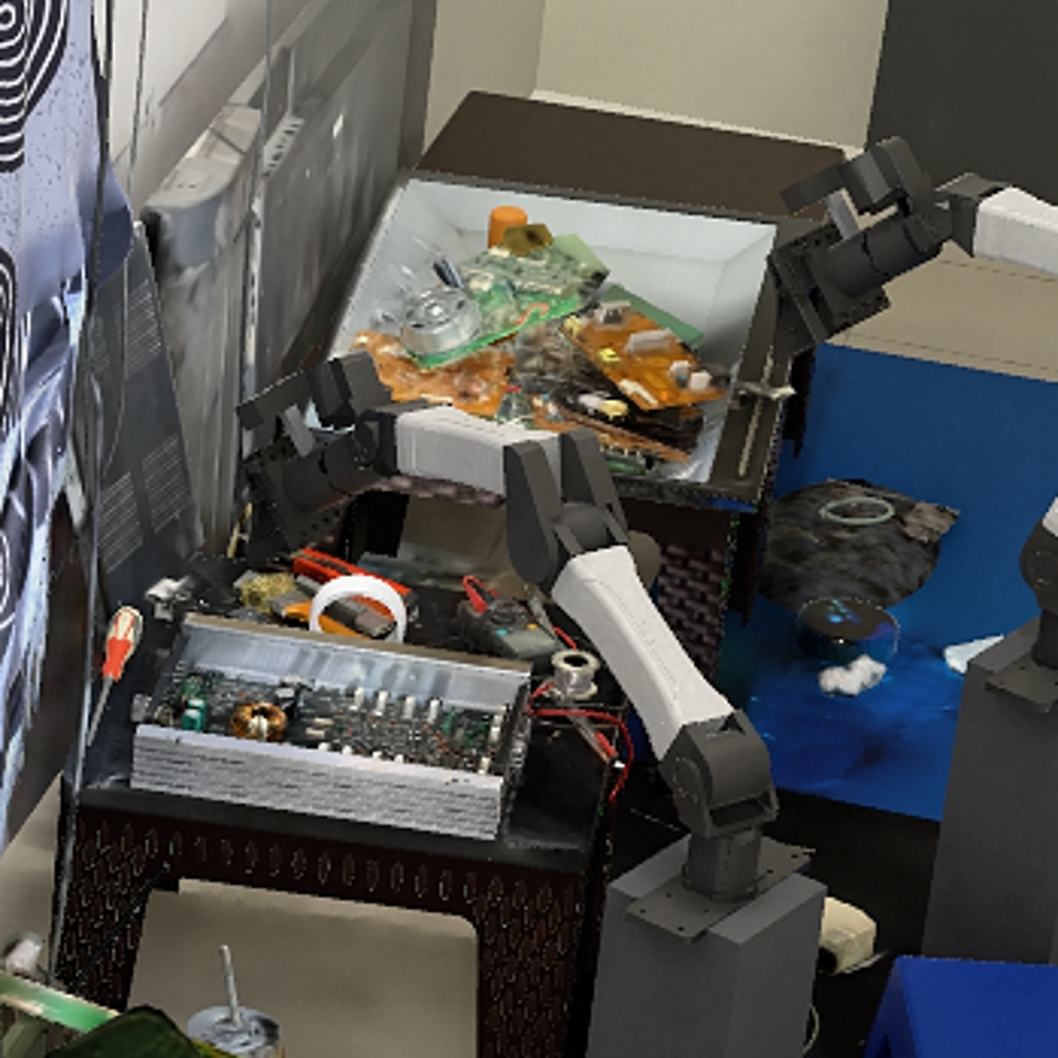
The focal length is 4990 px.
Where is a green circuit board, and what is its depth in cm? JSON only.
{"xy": [529, 283], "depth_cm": 513.8}
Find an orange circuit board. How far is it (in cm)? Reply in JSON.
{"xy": [616, 344], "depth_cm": 511.7}
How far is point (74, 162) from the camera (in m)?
4.373
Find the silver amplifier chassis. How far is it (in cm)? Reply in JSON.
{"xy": [310, 732], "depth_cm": 449.2}
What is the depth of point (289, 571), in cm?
482.5
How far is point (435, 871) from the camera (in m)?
4.419
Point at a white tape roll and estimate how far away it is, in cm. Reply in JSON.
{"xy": [389, 592], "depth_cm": 462.1}
